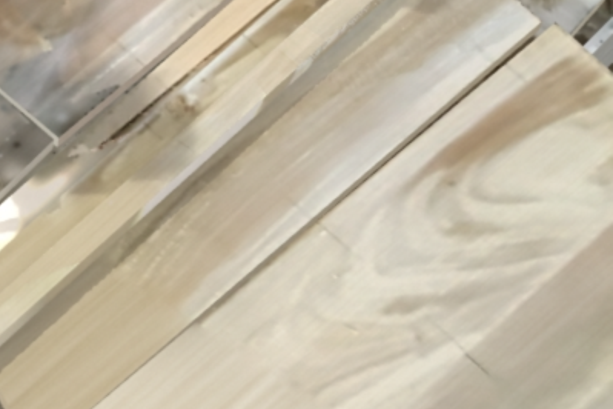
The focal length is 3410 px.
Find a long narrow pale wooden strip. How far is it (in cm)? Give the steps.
Location: (252, 86)
Opposite edges: (182, 130), (207, 158)
Size in the image = sqrt((207 - 182)^2 + (158 - 130)^2) = 38 px
Real size ≈ 4.1 cm
Depth = focal length * real size / size in the image = 3410 * 4.1 / 38 = 367.9 cm
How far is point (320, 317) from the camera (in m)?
3.711
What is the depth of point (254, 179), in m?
3.800
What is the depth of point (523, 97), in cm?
390.1
